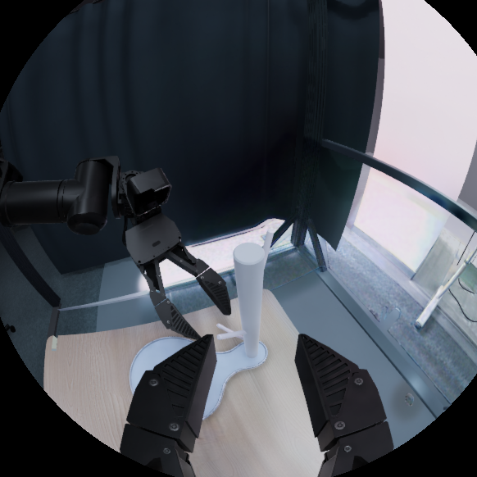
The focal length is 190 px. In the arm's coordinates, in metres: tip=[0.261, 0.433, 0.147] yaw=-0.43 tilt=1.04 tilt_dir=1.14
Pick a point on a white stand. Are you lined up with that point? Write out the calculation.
White stand: at (255, 356)
Where the gripper would land if it went straight down: (254, 379)
Gap right in the picture ≈ 0.001 m
Gap up in the picture ≈ 0.039 m
Picture right, in the arm's axes = (cos(yaw), sin(yaw)) = (cos(-0.43), sin(-0.43)) = (0.909, -0.417)
Picture up, in the arm's axes = (-sin(yaw), cos(yaw)) = (0.417, 0.909)
Move = gap right × picture right + gap up × picture up = 0.001 × (0.909, -0.417) + 0.039 × (0.417, 0.909) = (0.017, 0.035) m
Target = tip + move = (0.261, 0.433) + (0.017, 0.035) = (0.278, 0.468) m
Length of the move = √(0.017² + 0.035²) = 0.039 m
Lined up (within 0.02 m)? 0.039 ≥ 0.02, so no
